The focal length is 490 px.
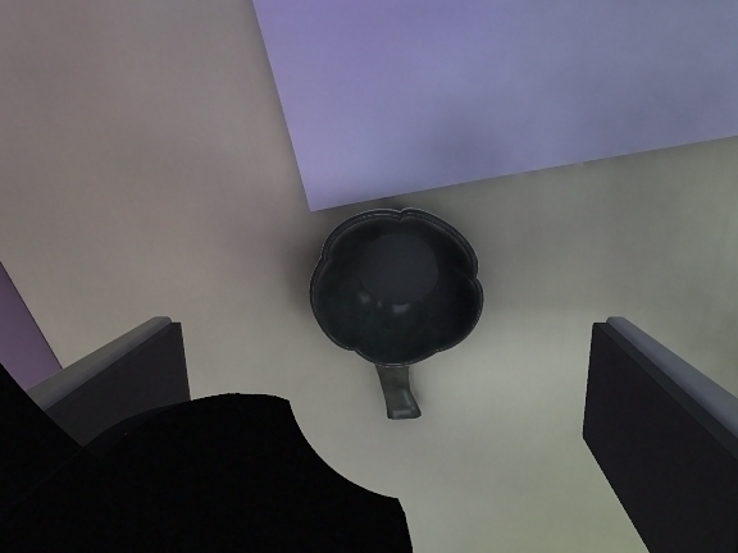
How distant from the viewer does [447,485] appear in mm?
265

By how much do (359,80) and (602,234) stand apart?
113 mm

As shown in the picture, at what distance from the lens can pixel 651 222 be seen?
7.42 inches

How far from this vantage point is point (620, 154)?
175 mm

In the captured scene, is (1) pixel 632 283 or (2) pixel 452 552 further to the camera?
(2) pixel 452 552

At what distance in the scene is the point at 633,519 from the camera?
0.082m

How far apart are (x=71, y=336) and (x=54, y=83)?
4.38 inches

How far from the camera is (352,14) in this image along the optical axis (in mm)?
164

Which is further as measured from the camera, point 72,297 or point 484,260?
point 72,297

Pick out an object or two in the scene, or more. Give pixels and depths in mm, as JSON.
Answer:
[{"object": "dark scalloped container", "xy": [431, 305], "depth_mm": 206}]

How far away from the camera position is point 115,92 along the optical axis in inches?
7.33

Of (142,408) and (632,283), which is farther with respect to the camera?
(632,283)

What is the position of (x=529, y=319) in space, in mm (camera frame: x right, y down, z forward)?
(72, 19, 214)

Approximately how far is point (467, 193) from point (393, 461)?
5.90 inches

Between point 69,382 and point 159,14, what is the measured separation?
0.141 m

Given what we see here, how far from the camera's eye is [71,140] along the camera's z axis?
0.642 feet

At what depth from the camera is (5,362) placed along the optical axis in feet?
0.731

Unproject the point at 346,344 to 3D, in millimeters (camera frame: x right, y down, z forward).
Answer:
(-8, 27, 198)
